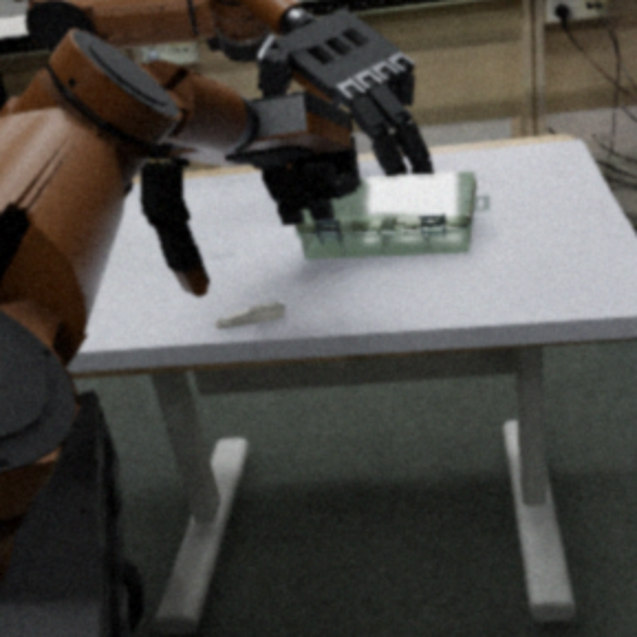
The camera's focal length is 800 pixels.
Question: Quick one: depth of the surface at (x=12, y=494) (centimeters)? Reply in plain English.
Answer: I'd estimate 24.4 cm.

Question: Quick one: depth of the surface at (x=331, y=457) (centimeters)? Reply in plain English.
Answer: I'd estimate 161.3 cm.

Question: Quick one: depth of the clear compartment organizer box @ (x=391, y=210) (centimeters)? Reply in plain English.
Answer: I'd estimate 88.0 cm.

Question: Quick one: depth of the surface at (x=589, y=600) (centimeters)? Reply in plain English.
Answer: I'd estimate 121.8 cm.

